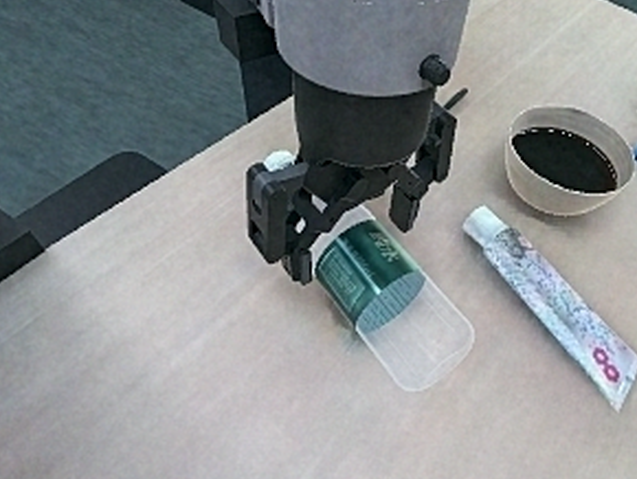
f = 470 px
So how far away from us is the round container seen at [554, 150] in this picture? Report lengths in centimetres. Roughly is fine. Digits only.
Answer:
43
Distance of the floral toothpaste tube seen at [512, 251] from the lens? Report lengths in centimetres. Roughly is fine. Digits only.
Answer:
36
Quick check: how far is point [198, 244] from point [93, 260]? Report lengths in centimetres. Roughly is fine. Digits only.
Answer:
8
please estimate depth for the clear bottle seen at [367, 271]
Report lengths in centimetres. Roughly is fine. Digits only.
Answer:
31
Looking at this photo, what's the depth of point [537, 352]? Report lengths in centimetres. Roughly is fine. Digits only.
Answer:
34
quick check: point [198, 244] or point [493, 414] closer to cam?
Answer:
point [493, 414]
Checking: how far is point [132, 365] from my camera right now? Report lengths in centimetres. Roughly is fine. Digits only.
Answer:
34
the depth at point [499, 150]? Report lengths in centimetres. Roughly is fine. Digits only.
Answer:
48
